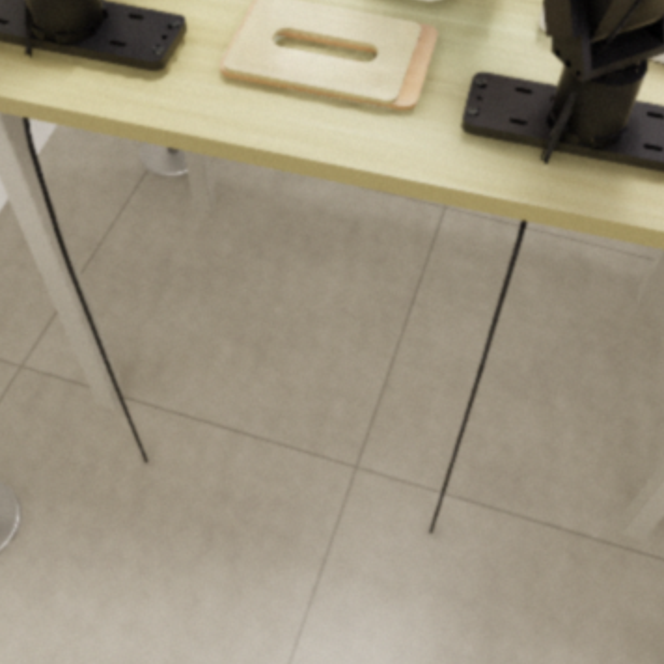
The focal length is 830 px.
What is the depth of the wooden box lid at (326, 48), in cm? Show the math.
True span ≈ 15.5 cm
Opposite edges: (241, 31), (410, 65)
Span in the image = √((410 − 241)² + (65 − 31)²) = 172 px
Depth = focal length × true span / span in the image = 830 × 15.5 / 172 = 74.8 cm
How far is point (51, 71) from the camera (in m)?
0.727
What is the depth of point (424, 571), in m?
1.245
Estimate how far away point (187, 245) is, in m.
1.587
